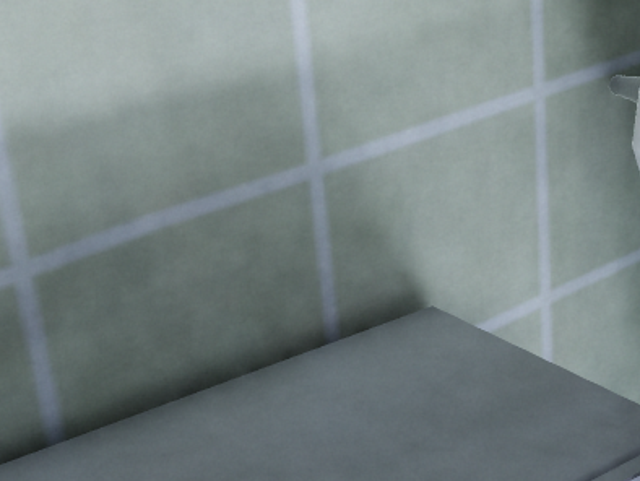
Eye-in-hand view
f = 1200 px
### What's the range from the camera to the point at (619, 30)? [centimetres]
From the viewpoint of this photo, the point at (619, 30) is 21.0 centimetres away.

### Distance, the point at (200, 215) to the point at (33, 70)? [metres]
A straight line from the point at (200, 215) to the point at (33, 70) would be 0.033 metres long.

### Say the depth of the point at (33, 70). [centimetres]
In this image, the depth of the point at (33, 70) is roughly 14.7 centimetres.

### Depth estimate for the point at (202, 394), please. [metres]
In camera coordinates, the point at (202, 394) has a depth of 0.174 metres.

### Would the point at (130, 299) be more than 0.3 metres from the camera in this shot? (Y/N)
N

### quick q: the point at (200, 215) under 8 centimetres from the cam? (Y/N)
N

